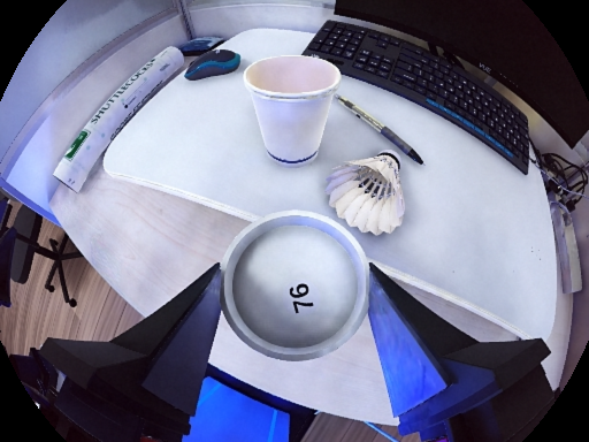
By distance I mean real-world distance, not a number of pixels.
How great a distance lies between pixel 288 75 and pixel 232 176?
10.7cm

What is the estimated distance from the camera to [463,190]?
19.8 cm

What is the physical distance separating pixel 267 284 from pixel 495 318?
238 mm

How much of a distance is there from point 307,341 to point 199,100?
0.31 m

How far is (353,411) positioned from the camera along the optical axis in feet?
0.53

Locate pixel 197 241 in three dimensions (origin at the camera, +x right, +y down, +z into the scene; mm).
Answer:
(-112, 23, 234)

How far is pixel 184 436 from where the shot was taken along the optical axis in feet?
0.88

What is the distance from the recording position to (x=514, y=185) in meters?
0.21

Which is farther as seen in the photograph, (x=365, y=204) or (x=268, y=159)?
(x=268, y=159)

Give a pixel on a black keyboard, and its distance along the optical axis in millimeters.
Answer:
[496,115], 221 millimeters

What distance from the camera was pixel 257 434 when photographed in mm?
399

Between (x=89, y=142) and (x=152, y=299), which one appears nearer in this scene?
(x=152, y=299)

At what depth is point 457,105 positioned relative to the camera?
23.7 centimetres

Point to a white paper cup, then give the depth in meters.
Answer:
[290,103], 0.123 meters

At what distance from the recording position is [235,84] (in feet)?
0.87

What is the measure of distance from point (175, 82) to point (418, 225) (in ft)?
1.35

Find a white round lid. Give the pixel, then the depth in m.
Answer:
(278, 305), 0.093 m

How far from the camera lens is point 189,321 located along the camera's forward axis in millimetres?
60

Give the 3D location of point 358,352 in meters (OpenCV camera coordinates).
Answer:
(0.065, 0.133, 0.188)

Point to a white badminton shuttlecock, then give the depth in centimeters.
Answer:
(345,189), 18.2 centimeters

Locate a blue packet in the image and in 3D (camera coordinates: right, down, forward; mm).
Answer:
(194, 46), at (-261, -457, 403)

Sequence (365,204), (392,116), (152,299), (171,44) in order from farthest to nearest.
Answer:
(171,44) → (392,116) → (152,299) → (365,204)
